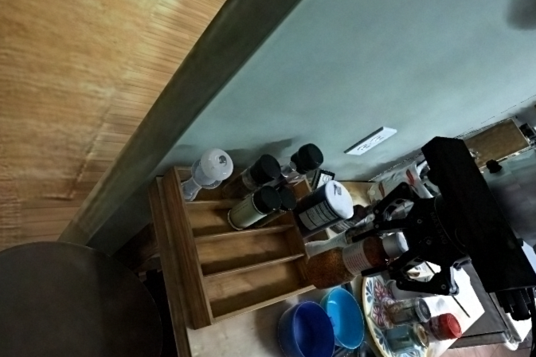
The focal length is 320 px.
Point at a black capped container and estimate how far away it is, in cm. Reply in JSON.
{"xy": [244, 184], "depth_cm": 61.5}
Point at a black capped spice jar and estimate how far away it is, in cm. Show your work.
Position in the image: (248, 215)
Edge pixels: (238, 204), (251, 223)
Size in the image = √((251 − 238)² + (223 − 204)²) = 23 px
Actual size ≈ 4.5 cm
Distance from the camera = focal length × actual size ÷ size in the image = 320 × 4.5 ÷ 23 = 62.6 cm
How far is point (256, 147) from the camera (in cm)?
62.5
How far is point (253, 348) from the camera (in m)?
0.556
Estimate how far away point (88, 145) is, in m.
1.543
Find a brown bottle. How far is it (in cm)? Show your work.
Position in the image: (318, 266)
Edge pixels: (341, 246), (353, 279)
Size in the image = √((353 − 341)² + (279 − 246)²) = 35 px
Actual size ≈ 4.7 cm
Distance from the camera = focal length × actual size ÷ size in the image = 320 × 4.7 ÷ 35 = 43.0 cm
